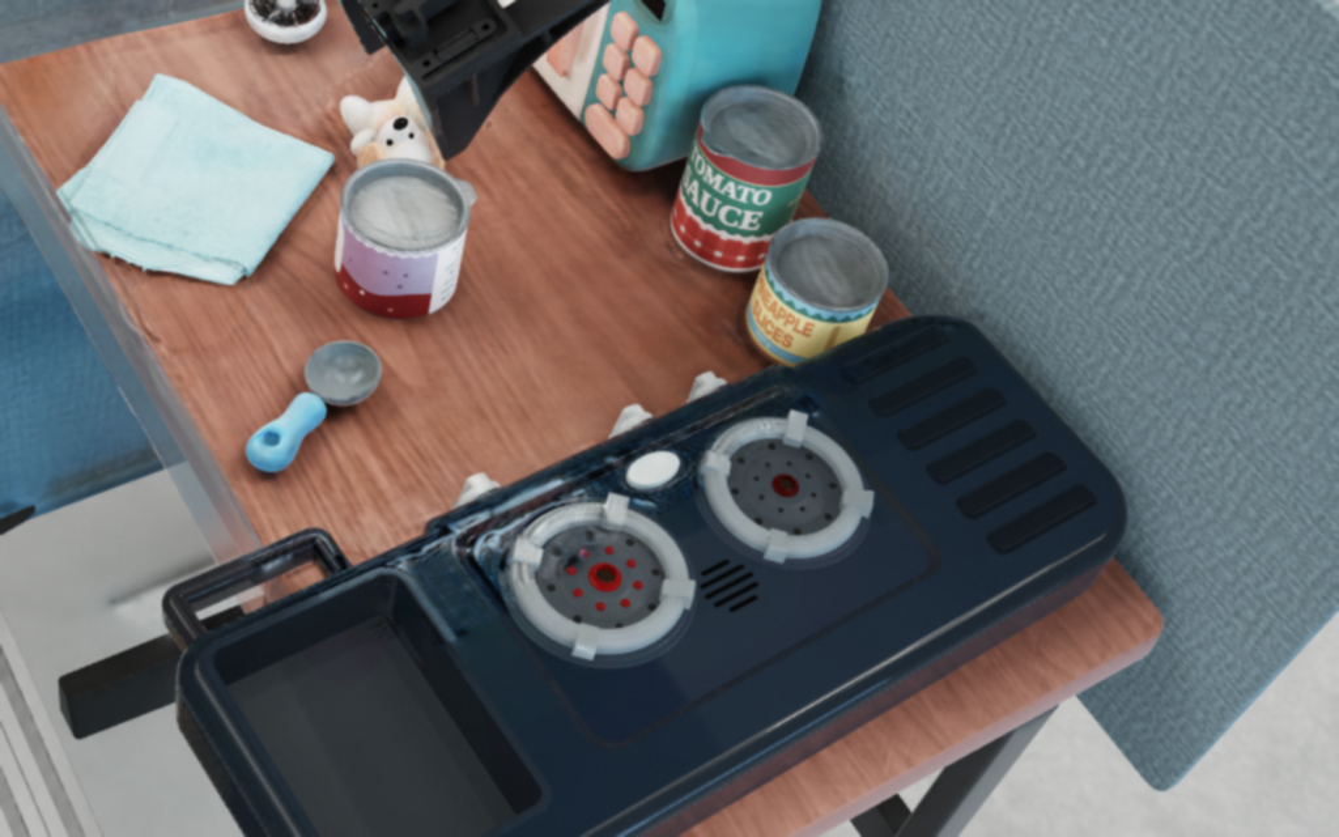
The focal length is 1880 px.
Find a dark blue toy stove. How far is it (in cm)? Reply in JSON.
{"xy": [802, 629], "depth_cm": 86.5}
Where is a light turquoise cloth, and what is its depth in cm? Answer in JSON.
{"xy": [208, 185], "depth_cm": 99.6}
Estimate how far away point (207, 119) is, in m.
1.02
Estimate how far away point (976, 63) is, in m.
0.96
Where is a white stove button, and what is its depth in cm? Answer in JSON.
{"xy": [653, 475], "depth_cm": 89.6}
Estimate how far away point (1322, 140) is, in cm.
80.3
